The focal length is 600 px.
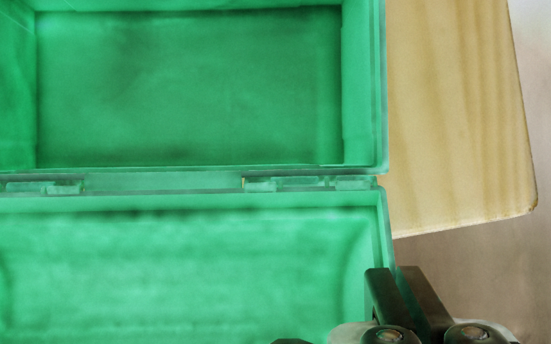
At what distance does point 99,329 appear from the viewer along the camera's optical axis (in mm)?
192

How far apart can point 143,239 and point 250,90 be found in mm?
80

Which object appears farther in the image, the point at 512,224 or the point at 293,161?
the point at 512,224

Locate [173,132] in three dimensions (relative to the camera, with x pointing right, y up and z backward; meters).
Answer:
(-0.041, 0.016, -0.241)

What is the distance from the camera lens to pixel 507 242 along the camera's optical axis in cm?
121.8

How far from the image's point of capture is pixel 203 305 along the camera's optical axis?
0.196 m

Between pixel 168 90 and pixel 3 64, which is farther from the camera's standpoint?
pixel 168 90

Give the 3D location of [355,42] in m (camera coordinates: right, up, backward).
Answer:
(0.028, 0.046, -0.213)

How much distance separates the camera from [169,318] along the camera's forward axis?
0.194 metres

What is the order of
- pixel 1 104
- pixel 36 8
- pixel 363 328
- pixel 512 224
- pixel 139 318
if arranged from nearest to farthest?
pixel 363 328 < pixel 139 318 < pixel 1 104 < pixel 36 8 < pixel 512 224

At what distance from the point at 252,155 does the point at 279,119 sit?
1.8 centimetres

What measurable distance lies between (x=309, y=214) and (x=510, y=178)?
109mm

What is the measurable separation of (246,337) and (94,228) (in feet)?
0.196

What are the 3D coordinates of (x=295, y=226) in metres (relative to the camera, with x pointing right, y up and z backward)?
(0.006, -0.017, -0.189)

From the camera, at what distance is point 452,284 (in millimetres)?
1217

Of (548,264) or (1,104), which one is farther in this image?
(548,264)

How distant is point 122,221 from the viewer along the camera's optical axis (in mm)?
186

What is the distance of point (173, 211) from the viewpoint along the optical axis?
188mm

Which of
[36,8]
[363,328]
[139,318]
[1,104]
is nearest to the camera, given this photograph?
[363,328]

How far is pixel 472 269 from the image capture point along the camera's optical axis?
1218mm

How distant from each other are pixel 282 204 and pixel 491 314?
3.802 ft

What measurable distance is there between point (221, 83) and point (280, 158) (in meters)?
0.038

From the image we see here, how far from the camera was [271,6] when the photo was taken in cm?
24.0
